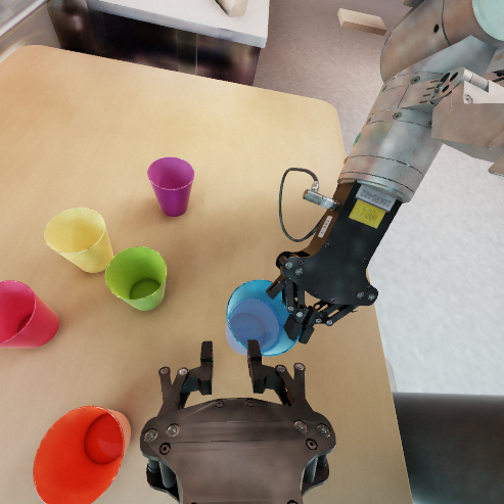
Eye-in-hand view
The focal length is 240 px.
the purple plastic cup at column 173, row 176 / the red plastic cup at column 85, row 445 distance: 0.407 m
width (the purple plastic cup at column 173, row 176): 0.070 m
true distance the green plastic cup at column 148, row 275 to the yellow plastic cup at column 79, row 235: 0.123 m
